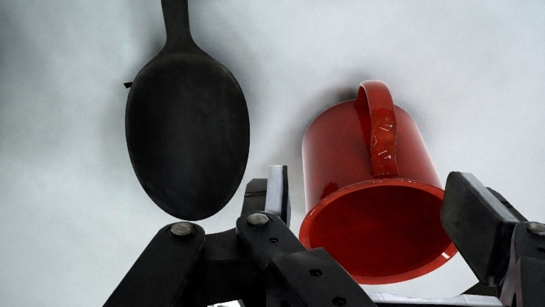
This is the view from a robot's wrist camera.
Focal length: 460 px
Work out how far the black spoon at (190,143) is from the camera's viewpoint. Measure in cm. Round it. Leave out the unit.
30
distance camera the point at (488,71)
Measure in cm. Round it. Leave out the unit.
28
Is the point at (481,221) at a shallower depth than the point at (366,60)? Reply YES or NO.
YES.
